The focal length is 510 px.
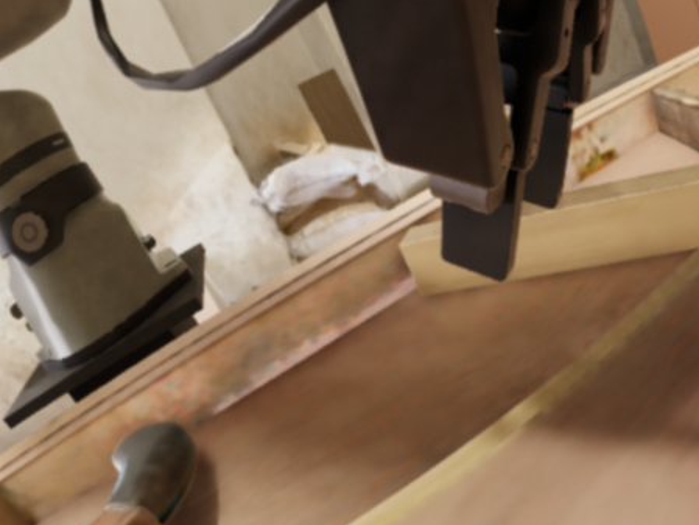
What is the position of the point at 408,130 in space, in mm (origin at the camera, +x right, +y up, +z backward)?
(12, 27, -99)

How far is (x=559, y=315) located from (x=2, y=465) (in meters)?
0.321

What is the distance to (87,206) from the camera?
1.330 ft

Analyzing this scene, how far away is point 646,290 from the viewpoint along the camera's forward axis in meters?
0.193

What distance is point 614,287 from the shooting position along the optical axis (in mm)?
206

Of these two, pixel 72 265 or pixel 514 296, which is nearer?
pixel 514 296

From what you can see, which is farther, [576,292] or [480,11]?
[576,292]

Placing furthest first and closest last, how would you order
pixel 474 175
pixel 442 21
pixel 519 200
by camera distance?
1. pixel 519 200
2. pixel 474 175
3. pixel 442 21

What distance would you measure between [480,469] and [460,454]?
0.55 inches

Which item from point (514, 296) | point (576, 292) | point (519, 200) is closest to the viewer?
point (519, 200)

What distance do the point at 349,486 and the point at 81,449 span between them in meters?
0.167

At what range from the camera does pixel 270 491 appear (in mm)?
190

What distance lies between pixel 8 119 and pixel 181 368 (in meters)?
0.285

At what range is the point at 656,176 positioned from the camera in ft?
0.675

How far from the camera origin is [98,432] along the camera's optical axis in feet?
0.802

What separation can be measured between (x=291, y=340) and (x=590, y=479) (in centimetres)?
20.3

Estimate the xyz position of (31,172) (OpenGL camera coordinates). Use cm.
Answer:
(-26.9, 8.0, -36.6)

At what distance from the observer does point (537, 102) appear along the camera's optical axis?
0.353 feet

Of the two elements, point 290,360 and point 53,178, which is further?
point 53,178

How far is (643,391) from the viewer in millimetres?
100

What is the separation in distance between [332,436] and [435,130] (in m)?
0.151

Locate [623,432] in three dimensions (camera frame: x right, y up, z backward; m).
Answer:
(0.059, -0.036, -0.093)

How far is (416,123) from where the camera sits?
0.314ft
